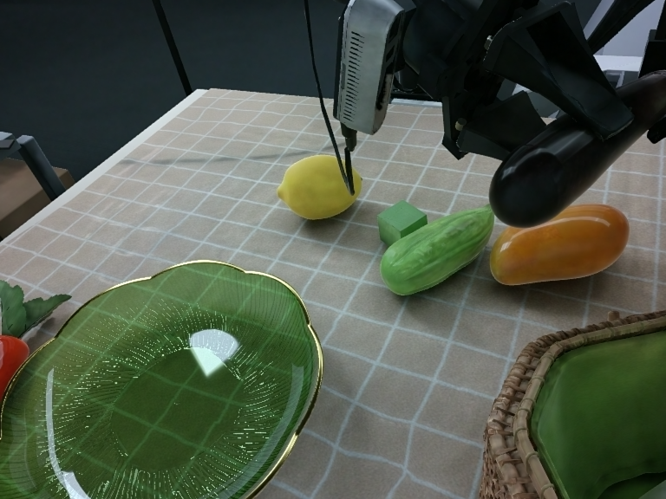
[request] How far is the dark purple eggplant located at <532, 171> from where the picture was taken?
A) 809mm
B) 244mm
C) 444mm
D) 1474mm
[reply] B)
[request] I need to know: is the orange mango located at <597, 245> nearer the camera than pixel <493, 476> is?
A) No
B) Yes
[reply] A)
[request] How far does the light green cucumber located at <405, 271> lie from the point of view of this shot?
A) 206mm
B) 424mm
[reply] B)
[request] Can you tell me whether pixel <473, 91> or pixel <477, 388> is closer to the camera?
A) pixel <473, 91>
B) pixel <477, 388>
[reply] A)
